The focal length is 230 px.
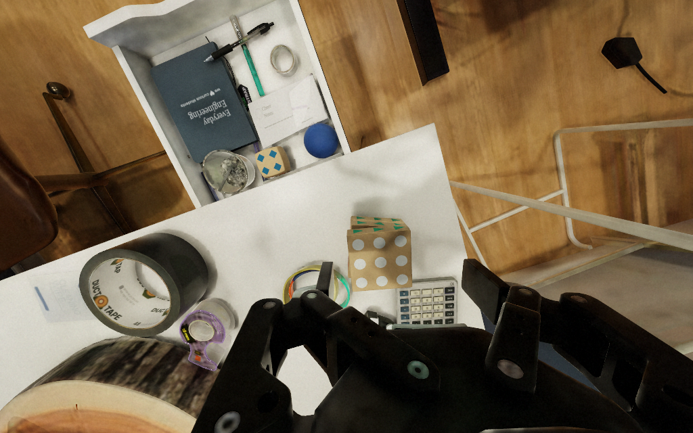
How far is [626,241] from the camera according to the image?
885 millimetres

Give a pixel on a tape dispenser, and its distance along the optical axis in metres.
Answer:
(202, 344), 0.271 metres

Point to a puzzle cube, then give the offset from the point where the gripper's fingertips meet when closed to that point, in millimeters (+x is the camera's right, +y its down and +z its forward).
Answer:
[375,249], offset (-9, -5, 39)

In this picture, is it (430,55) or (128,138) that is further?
(128,138)

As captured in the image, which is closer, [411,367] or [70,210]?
[411,367]

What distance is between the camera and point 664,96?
901mm

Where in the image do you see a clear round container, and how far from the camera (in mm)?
[210, 166], 446 mm

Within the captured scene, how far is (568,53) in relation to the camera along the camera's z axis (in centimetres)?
86.9

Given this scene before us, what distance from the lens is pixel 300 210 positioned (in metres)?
0.255

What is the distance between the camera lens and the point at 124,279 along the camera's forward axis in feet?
0.854

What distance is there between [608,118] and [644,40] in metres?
0.273

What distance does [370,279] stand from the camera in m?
0.213

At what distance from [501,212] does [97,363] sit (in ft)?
4.044

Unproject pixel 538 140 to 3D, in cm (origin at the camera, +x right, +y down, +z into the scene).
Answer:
(77.9, -30.9, 94.5)

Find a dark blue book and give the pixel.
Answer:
(206, 104)

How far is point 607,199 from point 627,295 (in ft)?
1.825

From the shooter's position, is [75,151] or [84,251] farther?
[75,151]

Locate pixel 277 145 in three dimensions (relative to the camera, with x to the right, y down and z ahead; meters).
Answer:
(-0.143, -0.147, 0.479)

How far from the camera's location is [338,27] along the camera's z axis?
33.70 inches

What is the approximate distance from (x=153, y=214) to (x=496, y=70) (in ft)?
5.049

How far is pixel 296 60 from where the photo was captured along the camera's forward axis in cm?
43.3

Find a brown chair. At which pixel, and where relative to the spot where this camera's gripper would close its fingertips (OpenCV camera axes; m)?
(26, 238), offset (-0.821, 0.020, 0.406)

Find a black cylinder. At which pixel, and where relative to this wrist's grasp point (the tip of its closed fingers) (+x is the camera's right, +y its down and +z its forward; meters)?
(132, 306), offset (-0.271, 0.064, 0.090)
